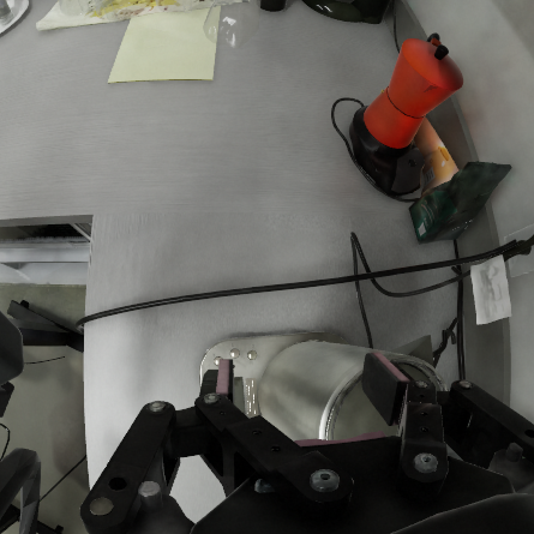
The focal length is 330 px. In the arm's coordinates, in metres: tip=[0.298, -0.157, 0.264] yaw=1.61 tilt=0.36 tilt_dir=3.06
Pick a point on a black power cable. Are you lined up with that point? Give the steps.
Black power cable: at (472, 258)
Spot straight below the gripper: (248, 351)
Error right in the image ≈ 0.295 m
Error up in the image ≈ 0.106 m
Image right, in the arm's axes = (cos(yaw), sin(yaw)) = (cos(1.61), sin(1.61)) = (-0.039, 0.999)
Image up, in the arm's axes = (-sin(yaw), cos(yaw)) = (-0.999, -0.039)
Move = error right * image right + error up * image up = 0.295 * (-0.039, 0.999) + 0.106 * (-0.999, -0.039) = (-0.117, 0.291) m
Target = tip + move = (0.298, -0.157) + (-0.117, 0.291) = (0.181, 0.134) m
Distance to move = sqrt((-0.117)^2 + 0.291^2) = 0.314 m
Lined up (within 0.02 m)? 0.314 >= 0.02, so no
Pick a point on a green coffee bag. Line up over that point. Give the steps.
Green coffee bag: at (462, 193)
Spot straight below the gripper: (248, 351)
Error right in the image ≈ 0.319 m
Error up in the image ≈ 0.211 m
Image right, in the arm's axes = (cos(yaw), sin(yaw)) = (cos(1.61), sin(1.61)) = (-0.039, 0.999)
Image up, in the arm's axes = (-sin(yaw), cos(yaw)) = (-0.999, -0.039)
Move = error right * image right + error up * image up = 0.319 * (-0.039, 0.999) + 0.211 * (-0.999, -0.039) = (-0.223, 0.310) m
Target = tip + move = (0.298, -0.157) + (-0.223, 0.310) = (0.075, 0.153) m
Distance to move = sqrt((-0.223)^2 + 0.310^2) = 0.382 m
Lined up already (within 0.02 m)? 0.382 >= 0.02, so no
